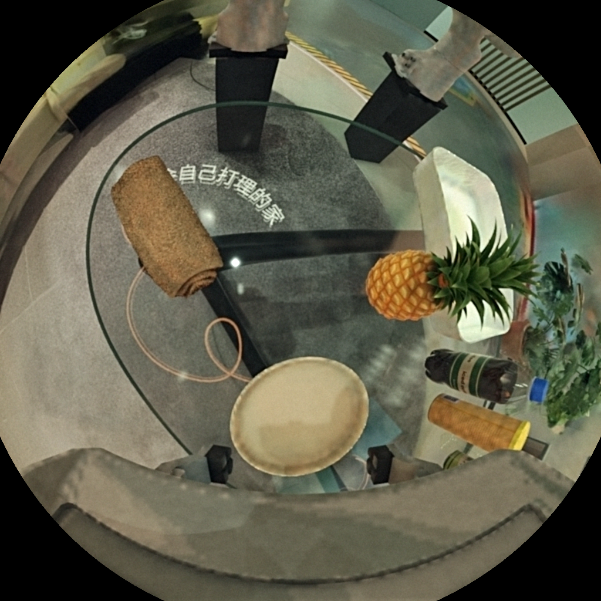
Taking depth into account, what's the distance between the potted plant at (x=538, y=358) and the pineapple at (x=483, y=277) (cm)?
124.4
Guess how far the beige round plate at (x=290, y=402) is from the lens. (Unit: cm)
28.7
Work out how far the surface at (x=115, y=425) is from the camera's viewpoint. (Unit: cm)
51.7
